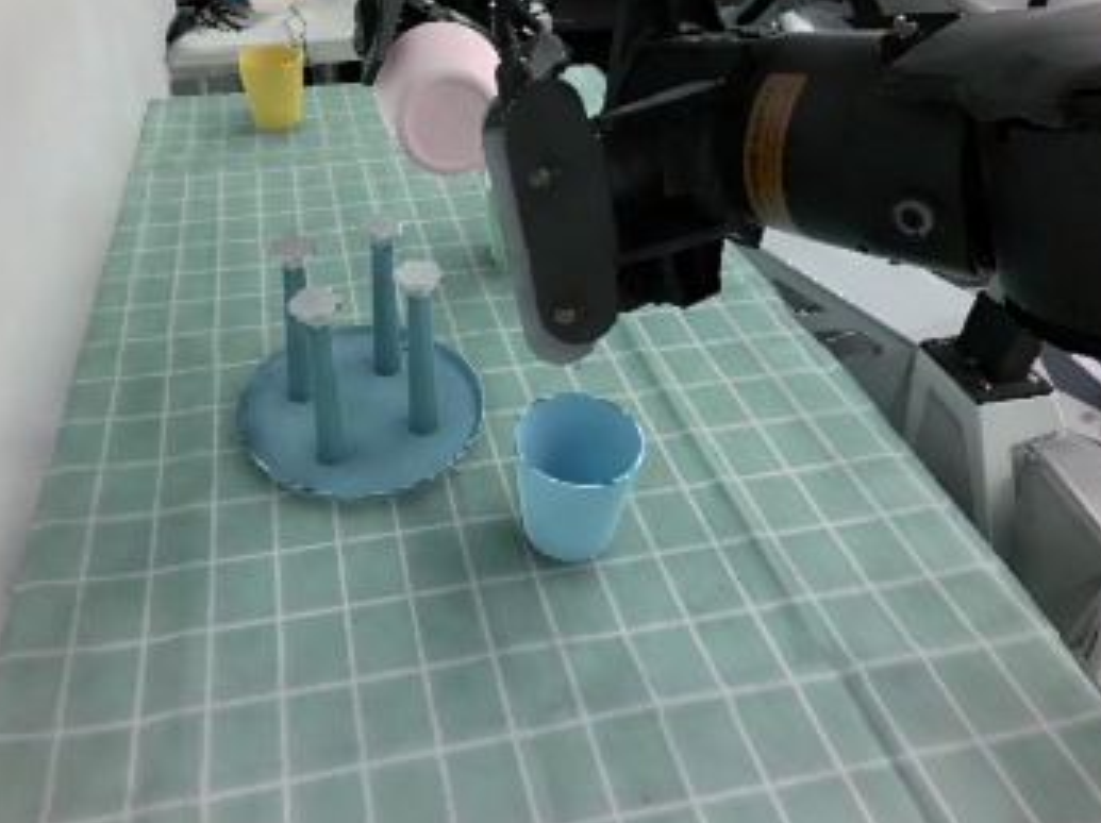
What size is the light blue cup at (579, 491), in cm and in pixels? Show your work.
Actual size ~ 10.1 cm
Edges: (579, 393), (579, 560)
Apparent size = 560 - 393 = 167 px
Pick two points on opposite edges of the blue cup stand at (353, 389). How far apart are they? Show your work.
Actual size ~ 18.5 cm
Edges: (302, 236), (389, 497)
Apparent size = sqrt((389 - 302)**2 + (497 - 236)**2) = 275 px
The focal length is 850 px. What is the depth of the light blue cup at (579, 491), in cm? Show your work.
Distance = focal length * actual size / apparent size = 850 * 10.1 / 167 = 51.4 cm
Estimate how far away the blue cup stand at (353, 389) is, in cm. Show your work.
Distance = focal length * actual size / apparent size = 850 * 18.5 / 275 = 57.2 cm
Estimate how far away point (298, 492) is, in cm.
57.3
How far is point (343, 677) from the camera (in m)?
0.47
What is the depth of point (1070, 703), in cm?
45.0
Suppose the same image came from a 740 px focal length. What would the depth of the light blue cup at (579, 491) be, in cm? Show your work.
Distance = focal length * actual size / apparent size = 740 * 10.1 / 167 = 44.8 cm
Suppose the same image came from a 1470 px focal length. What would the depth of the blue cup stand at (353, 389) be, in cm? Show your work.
Distance = focal length * actual size / apparent size = 1470 * 18.5 / 275 = 98.9 cm
